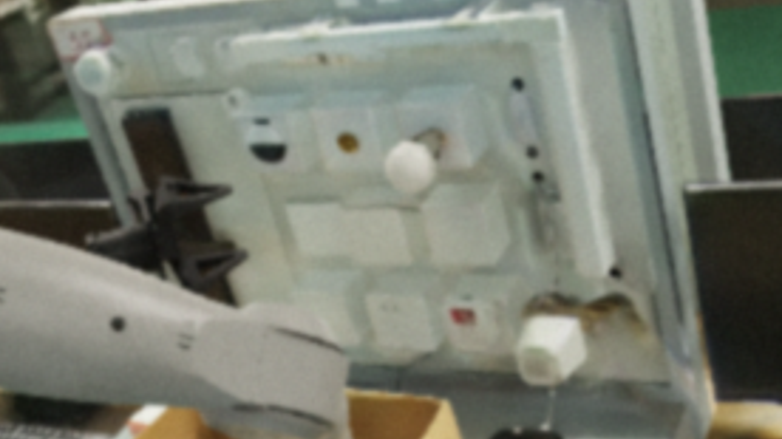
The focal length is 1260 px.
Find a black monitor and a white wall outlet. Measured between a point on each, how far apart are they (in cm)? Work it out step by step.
Black monitor: pixel (769, 273), depth ≈ 150.4 cm
White wall outlet: pixel (389, 307), depth ≈ 168.5 cm
Gap across the image ≈ 46.4 cm
Depth gap = 168.5 - 150.4 = 18.1 cm
Total distance = √(gap across the image² + depth gap²) = √(46.4² + 18.1²) = 49.8 cm
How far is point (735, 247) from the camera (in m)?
1.51
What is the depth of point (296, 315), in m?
1.00
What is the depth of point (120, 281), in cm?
91.5
